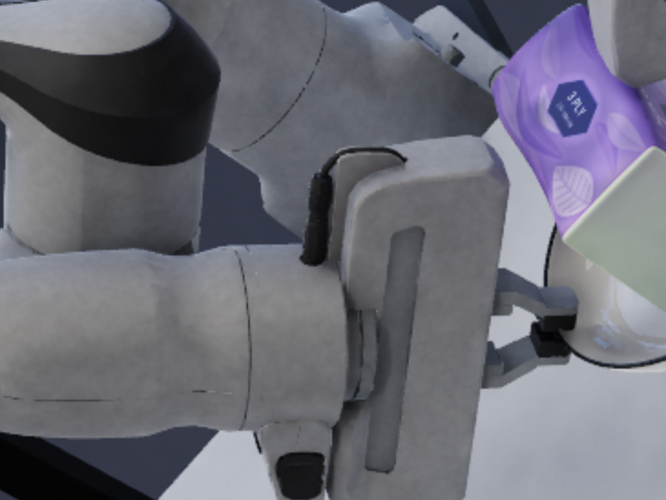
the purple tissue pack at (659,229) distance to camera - 1.21 metres
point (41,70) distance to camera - 1.24 metres
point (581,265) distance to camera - 1.34 metres
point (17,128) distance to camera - 1.26 metres
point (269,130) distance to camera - 1.62 metres
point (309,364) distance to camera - 1.24 metres
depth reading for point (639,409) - 1.38 metres
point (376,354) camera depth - 1.26 metres
